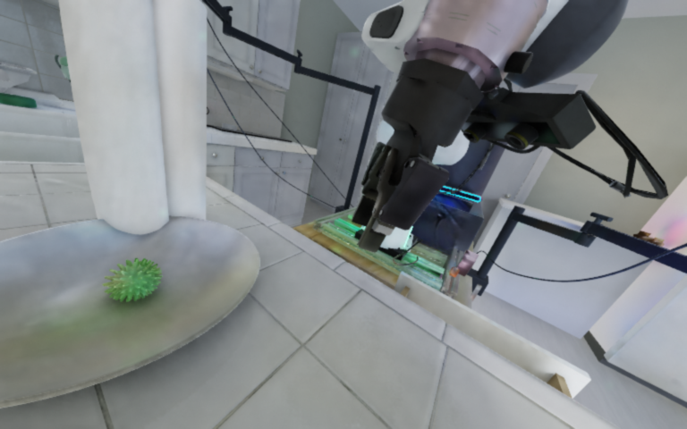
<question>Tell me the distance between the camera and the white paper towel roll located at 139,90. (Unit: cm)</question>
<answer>20.7 cm.</answer>
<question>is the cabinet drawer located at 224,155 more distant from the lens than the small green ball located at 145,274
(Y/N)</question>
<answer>Y.</answer>
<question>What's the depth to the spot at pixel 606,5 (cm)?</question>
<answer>17.3 cm.</answer>
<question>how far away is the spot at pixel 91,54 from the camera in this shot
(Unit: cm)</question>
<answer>18.2 cm.</answer>
